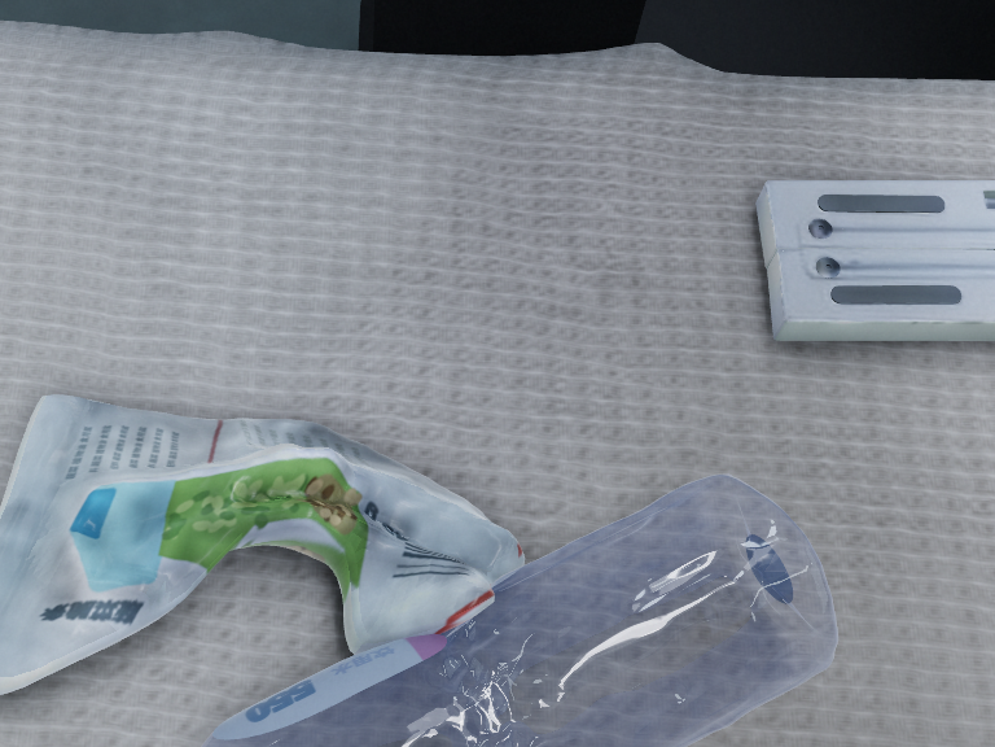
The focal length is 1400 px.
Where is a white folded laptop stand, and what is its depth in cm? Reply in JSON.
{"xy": [855, 272], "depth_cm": 50.8}
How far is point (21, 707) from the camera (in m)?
0.46
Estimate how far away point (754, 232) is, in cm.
53.4
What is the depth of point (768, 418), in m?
0.50
